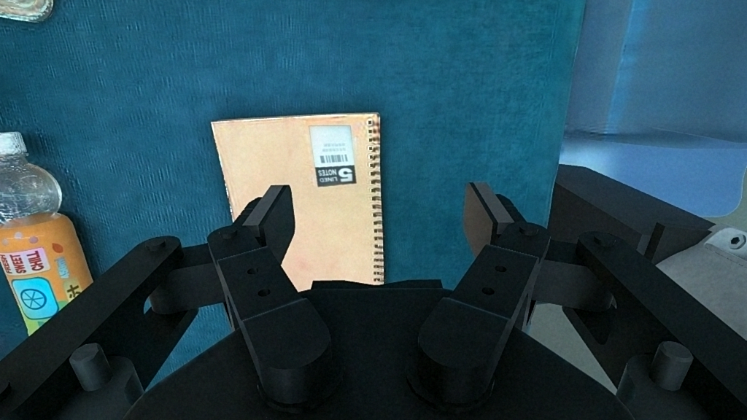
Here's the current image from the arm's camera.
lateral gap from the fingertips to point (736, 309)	Right: 30.0 cm.
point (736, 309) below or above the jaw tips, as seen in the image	Below.
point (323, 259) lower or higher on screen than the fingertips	Lower.
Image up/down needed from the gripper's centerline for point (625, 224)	Down.
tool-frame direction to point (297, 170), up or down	Down.
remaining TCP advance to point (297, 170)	19.7 cm.
